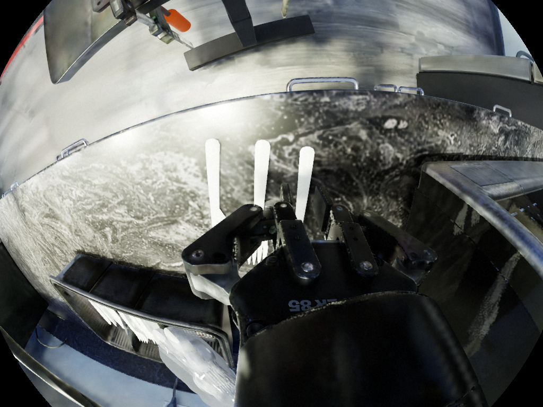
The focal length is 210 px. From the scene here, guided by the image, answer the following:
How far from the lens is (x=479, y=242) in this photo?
87 millimetres

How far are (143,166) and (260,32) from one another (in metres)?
0.797

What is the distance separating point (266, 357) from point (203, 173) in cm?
16.7

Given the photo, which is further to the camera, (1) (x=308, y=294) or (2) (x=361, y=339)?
(1) (x=308, y=294)

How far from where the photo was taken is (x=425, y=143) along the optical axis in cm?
16.3

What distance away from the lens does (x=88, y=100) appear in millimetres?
783

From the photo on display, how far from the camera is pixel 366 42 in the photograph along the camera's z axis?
2.323 ft

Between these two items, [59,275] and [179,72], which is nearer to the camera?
[59,275]

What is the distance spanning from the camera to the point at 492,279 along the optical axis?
7.1 centimetres

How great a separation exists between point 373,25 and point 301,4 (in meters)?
0.366

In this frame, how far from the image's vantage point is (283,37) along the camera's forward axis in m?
0.640

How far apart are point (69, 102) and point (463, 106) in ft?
5.708

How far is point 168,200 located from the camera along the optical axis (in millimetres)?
193

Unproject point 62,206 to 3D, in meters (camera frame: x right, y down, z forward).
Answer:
(-0.312, 0.004, 0.196)

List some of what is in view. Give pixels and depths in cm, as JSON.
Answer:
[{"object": "disposable fork", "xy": [303, 162], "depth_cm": 17.3}]

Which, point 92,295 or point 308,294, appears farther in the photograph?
point 92,295

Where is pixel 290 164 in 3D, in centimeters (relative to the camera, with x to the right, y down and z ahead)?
(1.7, -3.4, 17.7)

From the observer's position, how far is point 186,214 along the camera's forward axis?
20.2 cm
